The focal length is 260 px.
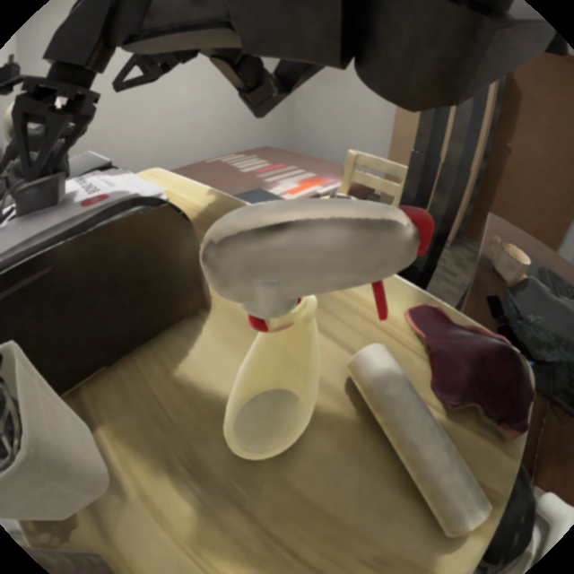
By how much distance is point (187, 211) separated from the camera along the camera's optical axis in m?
0.513

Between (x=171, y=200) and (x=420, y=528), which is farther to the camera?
(x=171, y=200)

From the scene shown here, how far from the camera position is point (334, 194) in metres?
1.169

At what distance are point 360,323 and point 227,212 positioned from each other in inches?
14.06

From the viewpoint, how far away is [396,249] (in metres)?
0.076

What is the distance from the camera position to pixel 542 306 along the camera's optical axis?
354mm

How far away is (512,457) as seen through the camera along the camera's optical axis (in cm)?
15.3

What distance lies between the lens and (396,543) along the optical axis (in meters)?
0.119

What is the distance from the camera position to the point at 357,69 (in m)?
0.131

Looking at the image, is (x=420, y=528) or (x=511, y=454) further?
(x=511, y=454)

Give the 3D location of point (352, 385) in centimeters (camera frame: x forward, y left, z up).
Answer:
(23.8, -6.5, -9.8)

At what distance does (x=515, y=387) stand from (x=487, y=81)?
0.287 m

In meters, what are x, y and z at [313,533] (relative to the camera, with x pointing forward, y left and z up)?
(0.134, -0.021, -0.192)

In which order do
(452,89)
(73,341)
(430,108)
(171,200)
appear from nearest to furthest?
(452,89)
(430,108)
(73,341)
(171,200)

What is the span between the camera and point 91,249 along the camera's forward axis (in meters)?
0.161

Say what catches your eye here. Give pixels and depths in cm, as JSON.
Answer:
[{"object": "cream chair", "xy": [383, 184], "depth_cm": 113.7}, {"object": "yellow spray bottle", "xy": [288, 404], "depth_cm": 13.0}, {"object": "off-white storage box", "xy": [50, 443], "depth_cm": 9.0}]

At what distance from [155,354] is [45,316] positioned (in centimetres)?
13.1

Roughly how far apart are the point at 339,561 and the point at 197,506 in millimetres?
123
